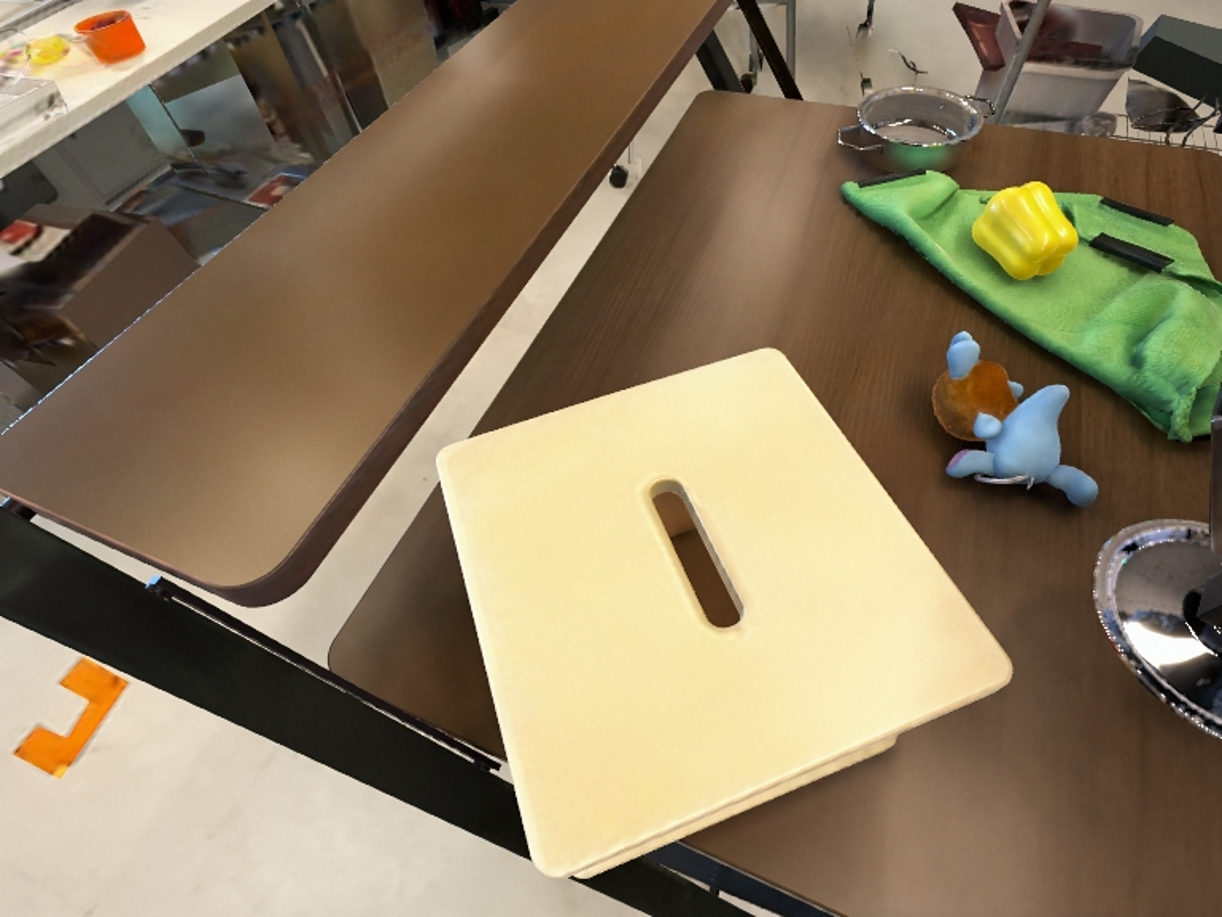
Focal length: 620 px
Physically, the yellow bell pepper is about 6.5cm in length.
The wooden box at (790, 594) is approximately 14.8cm in width.
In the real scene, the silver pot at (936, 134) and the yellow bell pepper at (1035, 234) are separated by 20.7cm, point to point.
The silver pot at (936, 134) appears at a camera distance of 55.1cm.
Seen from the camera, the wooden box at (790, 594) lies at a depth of 19.9cm.
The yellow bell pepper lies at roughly 40.2cm from the camera.
